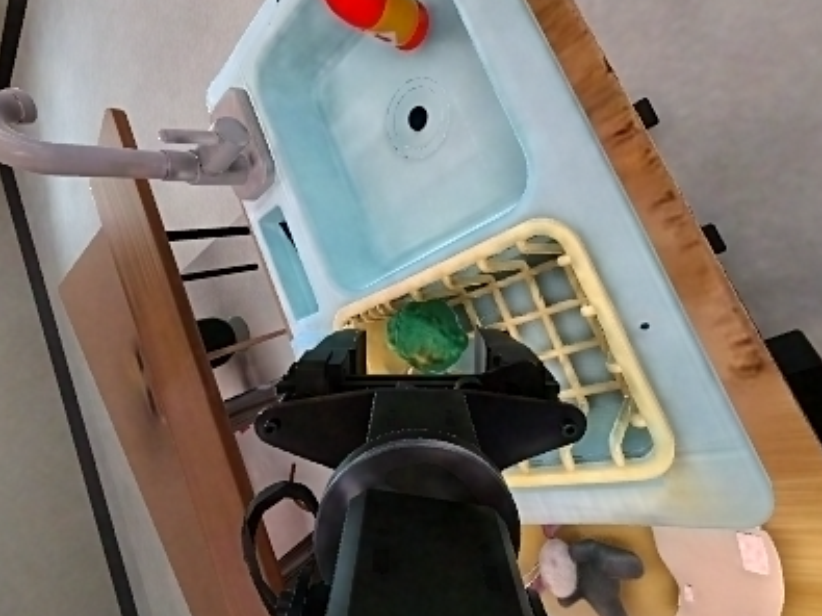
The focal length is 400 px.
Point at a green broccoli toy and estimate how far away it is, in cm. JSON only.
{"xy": [440, 334], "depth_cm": 25.2}
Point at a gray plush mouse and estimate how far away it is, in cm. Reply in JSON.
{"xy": [600, 571], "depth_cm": 27.1}
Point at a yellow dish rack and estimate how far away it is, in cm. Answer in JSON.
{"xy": [617, 346], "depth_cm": 18.2}
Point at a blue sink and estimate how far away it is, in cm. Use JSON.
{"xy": [365, 159], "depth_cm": 33.7}
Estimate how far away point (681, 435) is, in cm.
17.9
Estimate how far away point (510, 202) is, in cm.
26.6
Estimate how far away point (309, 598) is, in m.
0.066
